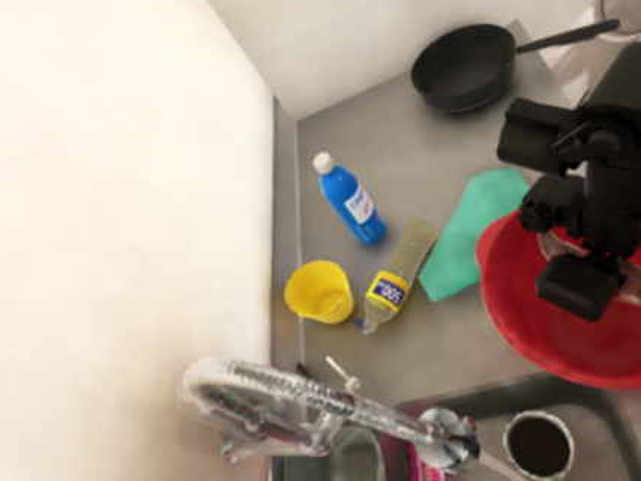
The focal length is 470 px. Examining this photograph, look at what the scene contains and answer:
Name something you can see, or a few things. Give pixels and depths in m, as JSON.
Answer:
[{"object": "yellow cup", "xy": [328, 284], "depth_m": 0.863}, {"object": "blue bottle", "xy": [362, 227], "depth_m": 0.844}, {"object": "black frying pan", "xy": [466, 78], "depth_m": 1.010}]

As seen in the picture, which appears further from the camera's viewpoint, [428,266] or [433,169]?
[433,169]

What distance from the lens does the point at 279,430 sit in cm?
47.2

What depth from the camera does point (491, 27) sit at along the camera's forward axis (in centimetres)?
98.6

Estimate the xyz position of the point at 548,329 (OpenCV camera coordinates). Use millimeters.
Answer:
(322, 126, 652)

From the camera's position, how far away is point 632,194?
1.237ft

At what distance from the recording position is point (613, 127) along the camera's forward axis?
316 millimetres

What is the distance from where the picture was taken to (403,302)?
0.792 metres

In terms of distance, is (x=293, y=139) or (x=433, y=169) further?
(x=293, y=139)

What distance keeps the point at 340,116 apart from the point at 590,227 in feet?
2.630

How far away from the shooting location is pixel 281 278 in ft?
2.819

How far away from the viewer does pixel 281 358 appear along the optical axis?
0.763 metres

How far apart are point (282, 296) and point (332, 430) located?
1.170 ft

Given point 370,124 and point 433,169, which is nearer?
point 433,169

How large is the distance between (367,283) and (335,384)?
0.187 metres

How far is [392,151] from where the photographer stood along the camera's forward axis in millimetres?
1001

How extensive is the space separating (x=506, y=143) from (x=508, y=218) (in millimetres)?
211

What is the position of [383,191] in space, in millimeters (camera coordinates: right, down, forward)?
(129, -99, 950)
